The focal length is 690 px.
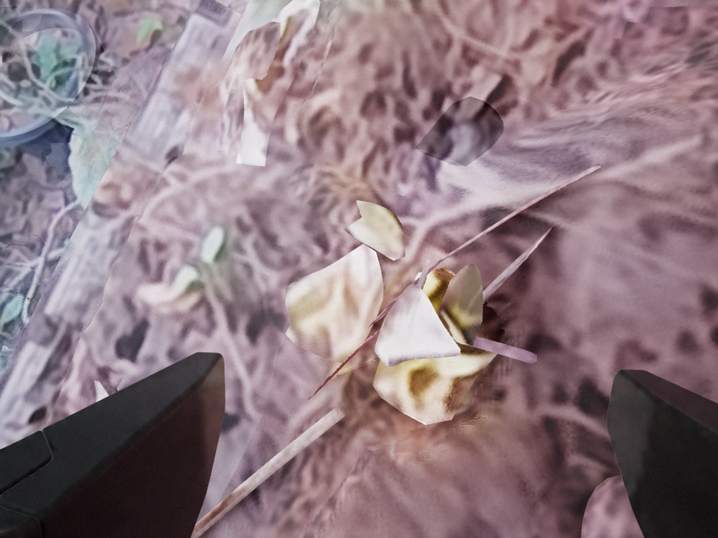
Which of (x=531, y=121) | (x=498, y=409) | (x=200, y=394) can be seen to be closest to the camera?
(x=200, y=394)

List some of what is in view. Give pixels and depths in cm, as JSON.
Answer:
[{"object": "dried cream leaf", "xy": [339, 327], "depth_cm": 20.5}, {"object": "dried arched leaf", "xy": [256, 120], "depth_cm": 24.3}, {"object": "dry twig", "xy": [265, 471], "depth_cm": 19.2}]

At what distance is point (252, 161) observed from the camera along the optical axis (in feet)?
0.80

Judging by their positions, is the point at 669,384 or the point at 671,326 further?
the point at 671,326

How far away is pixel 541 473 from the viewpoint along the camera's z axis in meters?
0.14

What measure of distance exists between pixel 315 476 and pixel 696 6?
16.8 cm

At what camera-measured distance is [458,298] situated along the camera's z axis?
0.14 metres

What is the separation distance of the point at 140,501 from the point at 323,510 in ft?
0.36

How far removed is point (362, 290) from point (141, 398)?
0.12 metres

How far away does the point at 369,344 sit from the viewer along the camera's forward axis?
0.20m

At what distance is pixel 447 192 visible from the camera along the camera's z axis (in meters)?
0.21

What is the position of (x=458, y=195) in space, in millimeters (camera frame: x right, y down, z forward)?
(29, -22, 205)

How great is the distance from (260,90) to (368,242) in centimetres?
7.3

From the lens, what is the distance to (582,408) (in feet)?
0.49

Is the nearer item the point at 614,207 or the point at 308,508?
the point at 614,207

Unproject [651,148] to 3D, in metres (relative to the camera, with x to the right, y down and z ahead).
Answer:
(0.065, -0.027, 0.154)

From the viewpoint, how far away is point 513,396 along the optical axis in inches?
6.31

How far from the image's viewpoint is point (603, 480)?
140 millimetres
